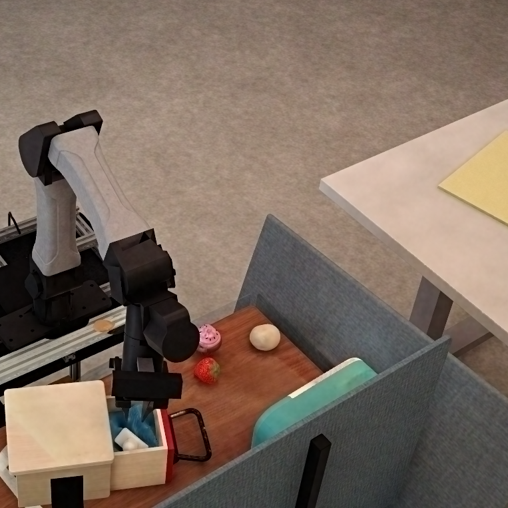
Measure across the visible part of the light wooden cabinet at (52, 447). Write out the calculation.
Physical size ~ 14.6 cm
Endpoints: (8, 452), (112, 442)
Apparent size = sqrt((112 - 8)**2 + (452 - 442)**2) = 104 px
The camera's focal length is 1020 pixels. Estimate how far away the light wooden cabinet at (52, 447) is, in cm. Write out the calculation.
Distance from the camera = focal length * physical size / apparent size = 1020 * 14.6 / 104 = 143.2 cm
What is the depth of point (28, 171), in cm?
148.2
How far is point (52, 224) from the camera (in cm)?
154.8
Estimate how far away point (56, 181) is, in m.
1.492
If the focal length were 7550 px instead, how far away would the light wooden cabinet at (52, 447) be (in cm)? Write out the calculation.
Distance from the camera = focal length * physical size / apparent size = 7550 * 14.6 / 104 = 1059.9 cm
